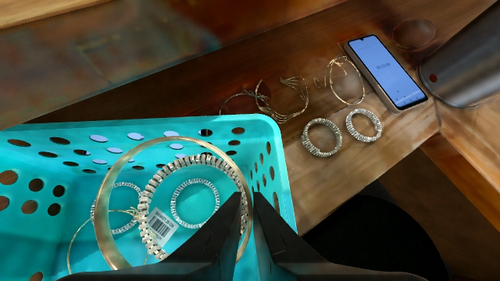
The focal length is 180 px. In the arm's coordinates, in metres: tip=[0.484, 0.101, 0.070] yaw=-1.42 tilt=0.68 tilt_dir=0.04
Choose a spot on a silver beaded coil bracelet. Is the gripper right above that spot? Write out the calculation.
Silver beaded coil bracelet: at (305, 139)
Spot straight below the gripper: (245, 200)
Error right in the picture ≈ 0.106 m
Error up in the picture ≈ 0.102 m
Picture right, in the arm's axes = (cos(yaw), sin(yaw)) = (cos(-1.42), sin(-1.42)) = (0.150, -0.989)
Picture up, in the arm's axes = (-sin(yaw), cos(yaw)) = (0.989, 0.150)
Move = error right × picture right + error up × picture up = 0.106 × (0.150, -0.989) + 0.102 × (0.989, 0.150) = (0.117, -0.090) m
Goal = tip + move = (0.484, 0.101) + (0.117, -0.090) = (0.601, 0.011) m
Distance to move = √(0.117² + (-0.090)²) = 0.148 m
Lined up (within 0.02 m)? 0.148 ≥ 0.02, so no
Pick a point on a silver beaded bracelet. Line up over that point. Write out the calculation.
Silver beaded bracelet: at (351, 129)
Spot straight below the gripper: (245, 200)
Error right in the picture ≈ 0.189 m
Error up in the picture ≈ 0.125 m
Picture right, in the arm's axes = (cos(yaw), sin(yaw)) = (cos(-1.42), sin(-1.42)) = (0.150, -0.989)
Picture up, in the arm's axes = (-sin(yaw), cos(yaw)) = (0.989, 0.150)
Move = error right × picture right + error up × picture up = 0.189 × (0.150, -0.989) + 0.125 × (0.989, 0.150) = (0.152, -0.168) m
Goal = tip + move = (0.484, 0.101) + (0.152, -0.168) = (0.636, -0.067) m
Distance to move = √(0.152² + (-0.168)²) = 0.227 m
Already lined up (within 0.02 m)? 0.227 ≥ 0.02, so no
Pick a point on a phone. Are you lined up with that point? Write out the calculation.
Phone: at (382, 80)
Spot straight below the gripper: (245, 200)
Error right in the picture ≈ 0.274 m
Error up in the picture ≈ 0.233 m
Picture right, in the arm's axes = (cos(yaw), sin(yaw)) = (cos(-1.42), sin(-1.42)) = (0.150, -0.989)
Picture up, in the arm's axes = (-sin(yaw), cos(yaw)) = (0.989, 0.150)
Move = error right × picture right + error up × picture up = 0.274 × (0.150, -0.989) + 0.233 × (0.989, 0.150) = (0.272, -0.236) m
Goal = tip + move = (0.484, 0.101) + (0.272, -0.236) = (0.756, -0.135) m
Distance to move = √(0.272² + (-0.236)²) = 0.360 m
Lined up (within 0.02 m)? 0.360 ≥ 0.02, so no
